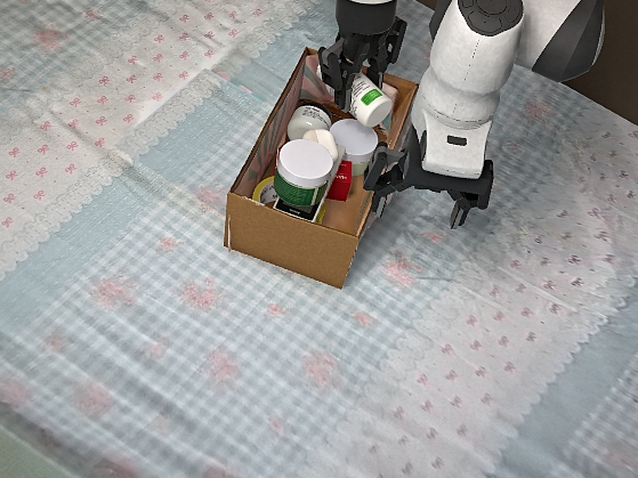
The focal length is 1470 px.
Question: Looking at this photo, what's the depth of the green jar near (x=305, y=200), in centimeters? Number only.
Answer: 182

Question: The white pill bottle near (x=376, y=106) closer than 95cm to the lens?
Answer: no

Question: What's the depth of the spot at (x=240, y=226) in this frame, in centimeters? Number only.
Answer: 181

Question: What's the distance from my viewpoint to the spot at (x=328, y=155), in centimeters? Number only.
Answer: 182

